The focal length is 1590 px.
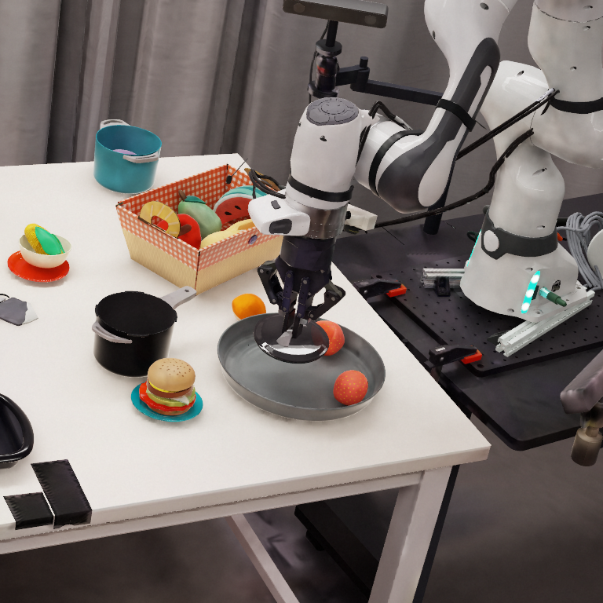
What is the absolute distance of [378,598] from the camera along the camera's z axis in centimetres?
242.2

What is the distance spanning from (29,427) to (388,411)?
1.757 feet

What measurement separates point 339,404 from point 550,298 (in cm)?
48.6

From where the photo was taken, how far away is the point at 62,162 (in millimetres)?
3427

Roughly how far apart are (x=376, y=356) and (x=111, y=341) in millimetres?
407

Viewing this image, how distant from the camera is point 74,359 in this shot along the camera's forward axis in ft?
7.506

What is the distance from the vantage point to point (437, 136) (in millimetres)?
2111

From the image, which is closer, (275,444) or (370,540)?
(275,444)

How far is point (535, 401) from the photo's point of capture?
249.0 cm

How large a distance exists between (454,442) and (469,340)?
0.343 meters

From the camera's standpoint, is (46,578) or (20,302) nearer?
(20,302)

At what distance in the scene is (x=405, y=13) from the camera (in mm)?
3578

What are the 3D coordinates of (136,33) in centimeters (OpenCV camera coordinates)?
(-34.8, -56.4, 335.3)

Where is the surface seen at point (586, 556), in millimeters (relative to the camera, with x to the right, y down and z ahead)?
(602, 537, 3358)

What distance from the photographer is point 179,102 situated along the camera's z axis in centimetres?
344.8

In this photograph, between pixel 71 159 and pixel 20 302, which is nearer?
pixel 20 302

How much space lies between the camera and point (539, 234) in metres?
2.554
